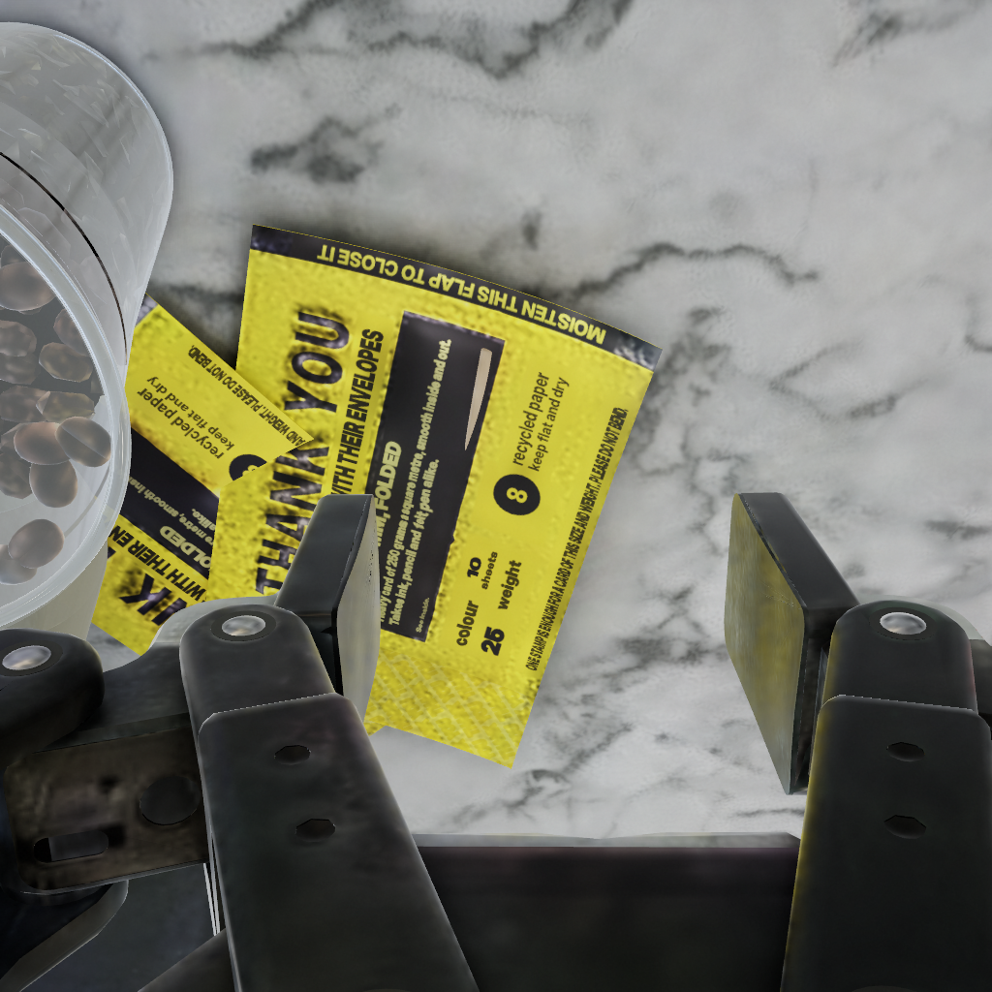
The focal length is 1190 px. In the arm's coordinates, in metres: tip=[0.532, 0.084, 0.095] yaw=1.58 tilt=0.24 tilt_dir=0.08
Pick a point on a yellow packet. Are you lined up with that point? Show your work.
Yellow packet: pixel (447, 625)
Spot straight below the gripper: (513, 169)
Error right in the picture ~ -0.019 m
Error up in the picture ~ -0.130 m
Picture right, in the arm's axes = (cos(yaw), sin(yaw)) = (cos(1.58), sin(1.58)) = (-0.009, 1.000)
Picture up, in the arm's axes = (-sin(yaw), cos(yaw)) = (-1.000, -0.009)
Move = error right * picture right + error up * picture up = -0.019 * (-0.009, 1.000) + (-0.130) * (-1.000, -0.009) = (0.130, -0.018) m
New position = tip + move = (0.532, 0.084) + (0.130, -0.018) = (0.662, 0.066) m
Distance to move = sqrt(0.130**2 + (-0.018)**2) = 0.131 m
Lined up (within 0.02 m)? 0.131 >= 0.02, so no
